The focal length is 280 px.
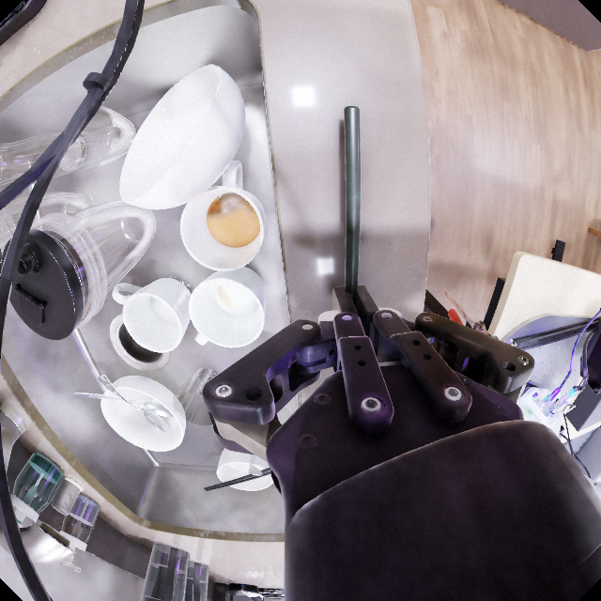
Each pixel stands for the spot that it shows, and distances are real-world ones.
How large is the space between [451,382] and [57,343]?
1.727 ft

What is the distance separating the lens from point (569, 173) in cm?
91.8

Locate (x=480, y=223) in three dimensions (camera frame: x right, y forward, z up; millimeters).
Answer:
(809, 1059, 349)

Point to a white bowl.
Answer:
(196,114)

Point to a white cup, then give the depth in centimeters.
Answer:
(232, 225), 32.3 centimeters

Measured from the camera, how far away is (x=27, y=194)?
0.270m

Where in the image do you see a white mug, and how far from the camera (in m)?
[223,302], 0.376 m

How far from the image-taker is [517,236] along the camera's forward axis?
1.084 metres

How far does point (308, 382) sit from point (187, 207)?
0.223 m

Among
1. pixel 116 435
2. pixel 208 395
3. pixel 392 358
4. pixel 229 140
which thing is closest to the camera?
pixel 208 395

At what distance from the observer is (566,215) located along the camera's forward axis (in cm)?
102.5

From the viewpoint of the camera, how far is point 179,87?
0.760 ft

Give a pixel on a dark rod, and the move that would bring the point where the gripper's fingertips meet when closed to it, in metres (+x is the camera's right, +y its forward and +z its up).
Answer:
[354,162], offset (-0.002, -0.045, 0.069)

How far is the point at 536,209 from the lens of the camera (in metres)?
1.021

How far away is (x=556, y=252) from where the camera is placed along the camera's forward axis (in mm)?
1074

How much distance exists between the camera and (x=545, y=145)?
2.854ft

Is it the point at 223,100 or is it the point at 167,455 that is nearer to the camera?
the point at 223,100

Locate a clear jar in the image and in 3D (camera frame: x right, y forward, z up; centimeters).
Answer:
(108,242), at (-16.9, 20.5, 5.1)

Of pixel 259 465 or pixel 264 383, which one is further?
pixel 259 465

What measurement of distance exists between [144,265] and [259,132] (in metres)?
0.239

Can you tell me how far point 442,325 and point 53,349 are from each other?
52.0cm

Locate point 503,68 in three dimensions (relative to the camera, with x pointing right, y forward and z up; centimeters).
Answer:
(92.1, 72.2, 105.3)
